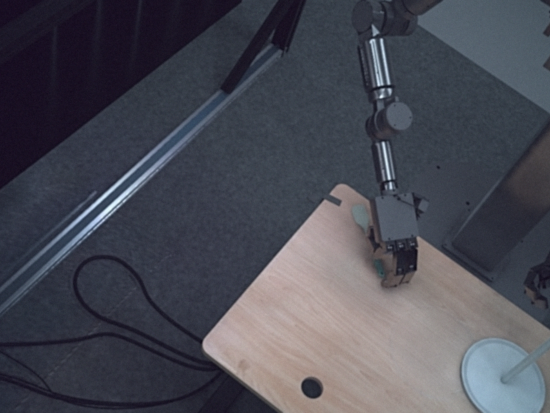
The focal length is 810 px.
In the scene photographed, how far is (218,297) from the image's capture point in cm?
248.0

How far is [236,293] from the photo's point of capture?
2.505 m

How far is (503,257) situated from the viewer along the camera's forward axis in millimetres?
2184

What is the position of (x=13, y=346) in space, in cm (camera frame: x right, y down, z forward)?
(-72.5, 38.9, 224.6)

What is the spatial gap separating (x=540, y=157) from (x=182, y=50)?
5.101 feet

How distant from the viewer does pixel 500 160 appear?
3096 mm

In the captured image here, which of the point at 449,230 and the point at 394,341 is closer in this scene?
the point at 394,341

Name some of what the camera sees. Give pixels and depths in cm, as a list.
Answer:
- green handled spatula (358, 216): 200.5 cm
- white hook stand (512, 377): 180.5 cm

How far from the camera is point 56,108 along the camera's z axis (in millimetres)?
2504

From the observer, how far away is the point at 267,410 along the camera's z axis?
7.609 feet

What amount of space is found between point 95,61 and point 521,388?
5.178 ft

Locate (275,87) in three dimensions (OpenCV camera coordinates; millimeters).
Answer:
(3, -446, 3021)

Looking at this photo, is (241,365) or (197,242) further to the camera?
(197,242)

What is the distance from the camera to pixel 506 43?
3.501 metres

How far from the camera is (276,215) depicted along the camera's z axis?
2701 millimetres

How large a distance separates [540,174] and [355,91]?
1.283 meters

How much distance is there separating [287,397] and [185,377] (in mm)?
676

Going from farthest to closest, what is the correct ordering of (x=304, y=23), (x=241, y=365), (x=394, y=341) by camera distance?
1. (x=304, y=23)
2. (x=394, y=341)
3. (x=241, y=365)
